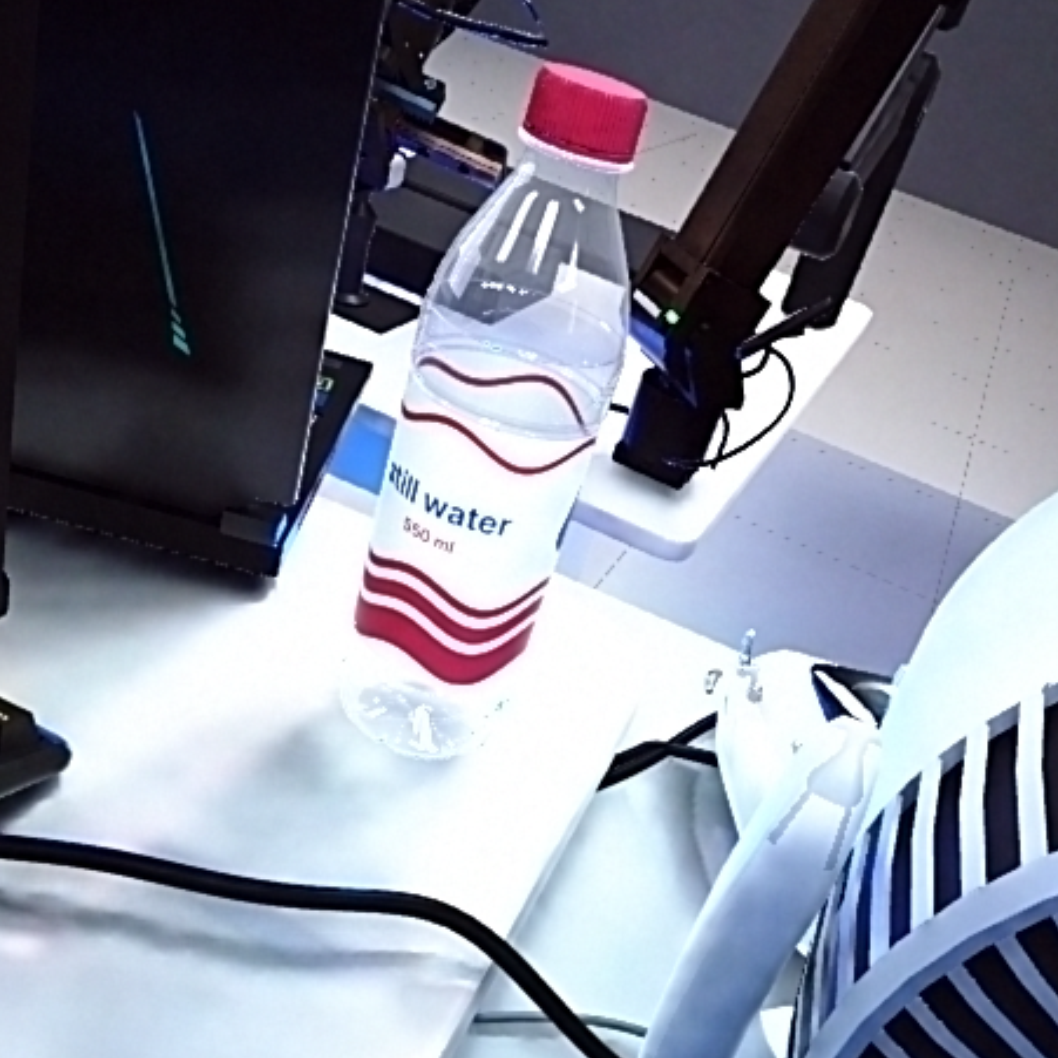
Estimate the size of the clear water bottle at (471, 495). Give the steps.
Real size ≈ 20.1 cm
Edge pixels: (391, 748), (579, 157)
Size in pixels = √((579 − 391)² + (748 − 157)²) = 620 px
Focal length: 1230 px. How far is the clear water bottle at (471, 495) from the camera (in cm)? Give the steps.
Distance = focal length × real size ÷ size in pixels = 1230 × 20.1 ÷ 620 = 39.9 cm
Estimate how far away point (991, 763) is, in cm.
19.9
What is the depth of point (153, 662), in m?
0.448
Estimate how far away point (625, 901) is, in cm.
49.4
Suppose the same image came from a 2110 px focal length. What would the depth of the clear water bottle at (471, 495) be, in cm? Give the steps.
Distance = focal length × real size ÷ size in pixels = 2110 × 20.1 ÷ 620 = 68.4 cm
